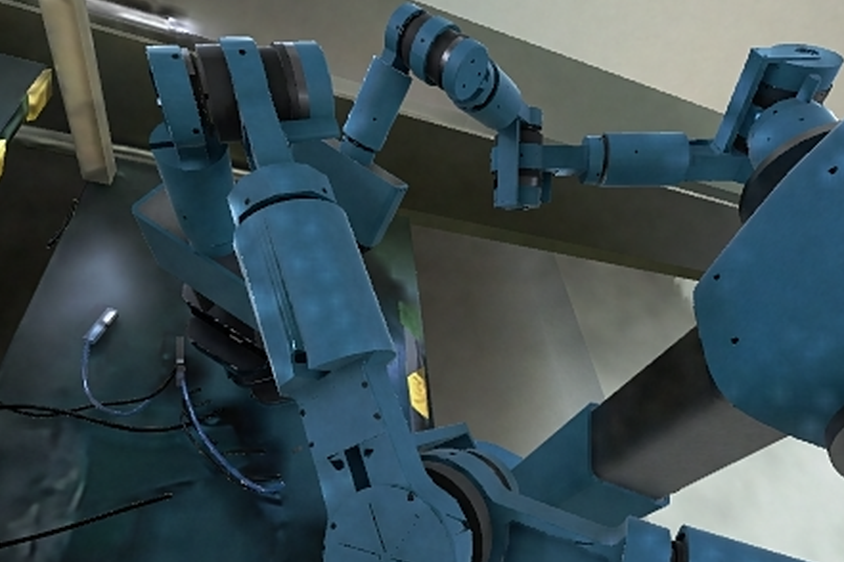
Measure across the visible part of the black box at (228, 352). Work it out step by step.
Actual size ≈ 10.8 cm
Opposite edges: (186, 326), (259, 372)
Size in the image = √((259 − 186)² + (372 − 326)²) = 86 px
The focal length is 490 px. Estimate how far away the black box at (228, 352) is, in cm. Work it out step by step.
Distance = focal length × actual size / size in the image = 490 × 10.8 / 86 = 61.5 cm
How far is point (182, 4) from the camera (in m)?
1.213
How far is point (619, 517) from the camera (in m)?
0.783
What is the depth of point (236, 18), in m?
1.266
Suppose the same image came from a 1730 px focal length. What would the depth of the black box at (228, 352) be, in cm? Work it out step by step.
Distance = focal length × actual size / size in the image = 1730 × 10.8 / 86 = 217.3 cm
